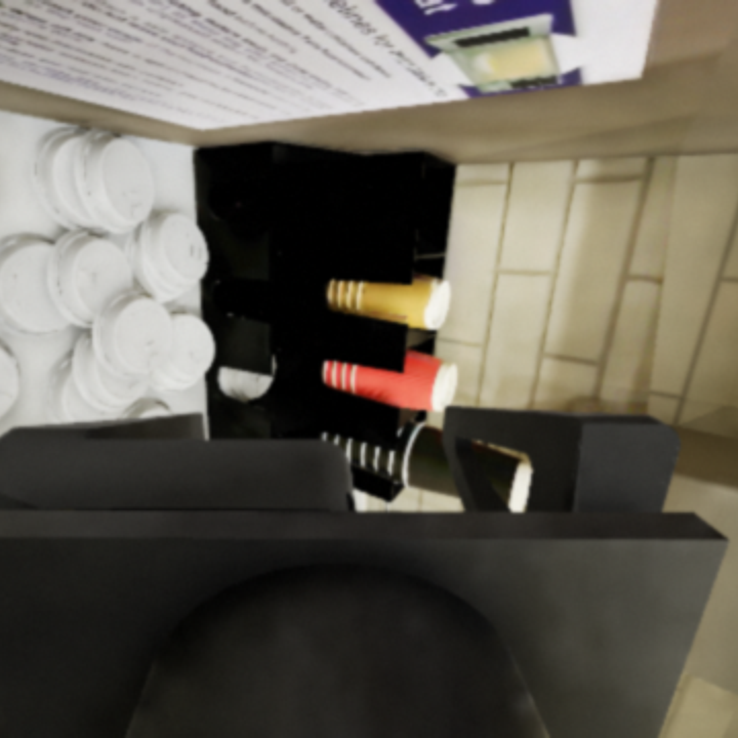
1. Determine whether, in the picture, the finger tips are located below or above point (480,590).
Above.
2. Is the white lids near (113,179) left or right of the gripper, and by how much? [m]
0.170 meters to the left.
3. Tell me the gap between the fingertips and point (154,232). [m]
0.333 meters.
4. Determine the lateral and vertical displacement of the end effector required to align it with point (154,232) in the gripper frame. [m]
0.156 meters to the left, then 0.064 meters up.
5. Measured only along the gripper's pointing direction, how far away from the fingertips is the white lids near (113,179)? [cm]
24.6 centimeters.
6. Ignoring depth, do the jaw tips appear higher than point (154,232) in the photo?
No.
